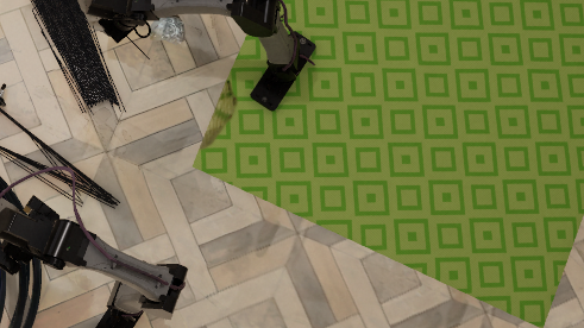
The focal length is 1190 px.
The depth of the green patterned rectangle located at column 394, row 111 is 2.88 m.
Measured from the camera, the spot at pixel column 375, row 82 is 2.89 m away.
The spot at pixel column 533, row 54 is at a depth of 3.00 m.
